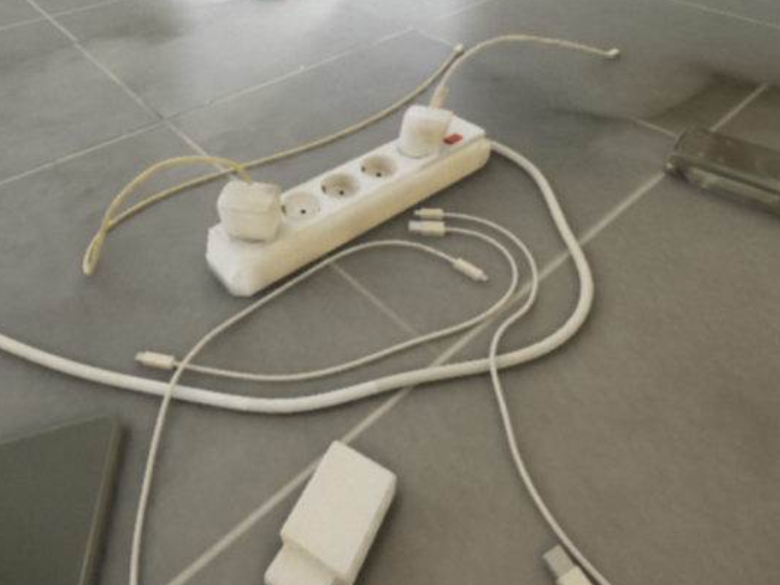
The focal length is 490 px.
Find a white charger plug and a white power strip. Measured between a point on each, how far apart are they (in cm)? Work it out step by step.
White charger plug: pixel (315, 546), depth: about 25.8 cm
White power strip: pixel (381, 185), depth: about 44.2 cm
Difference across the image: about 22.2 cm
Depth difference = 44.2 - 25.8 = 18.4 cm
Straight-line distance = sqrt(difference across the image^2 + depth difference^2) = sqrt(22.2^2 + 18.4^2) = 28.8 cm
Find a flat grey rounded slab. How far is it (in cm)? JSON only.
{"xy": [13, 516], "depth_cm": 27.9}
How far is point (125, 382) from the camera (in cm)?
34.3
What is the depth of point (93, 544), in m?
0.270
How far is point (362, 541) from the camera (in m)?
0.259
